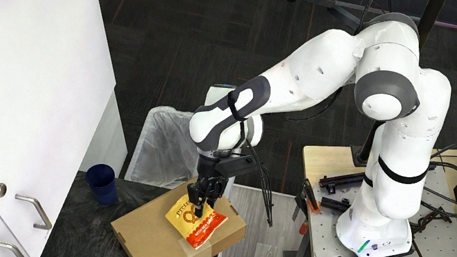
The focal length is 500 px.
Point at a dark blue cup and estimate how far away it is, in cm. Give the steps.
Location: (105, 180)
Opposite edges: (91, 190), (115, 177)
Size in pixels = sqrt((115 - 91)^2 + (190 - 177)^2) = 27 px
Actual size ≈ 7.8 cm
Distance = focal length * actual size / size in pixels = 500 * 7.8 / 27 = 144.4 cm
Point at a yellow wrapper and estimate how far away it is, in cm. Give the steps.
Location: (182, 219)
Opposite edges: (177, 201), (212, 234)
Size in pixels = sqrt((212 - 177)^2 + (234 - 201)^2) = 48 px
Actual size ≈ 13.1 cm
Distance = focal length * actual size / size in pixels = 500 * 13.1 / 48 = 136.5 cm
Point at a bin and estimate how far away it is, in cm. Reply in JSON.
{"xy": [141, 142], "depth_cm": 183.1}
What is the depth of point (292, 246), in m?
2.473
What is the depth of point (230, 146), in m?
1.152
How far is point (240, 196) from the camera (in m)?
2.582
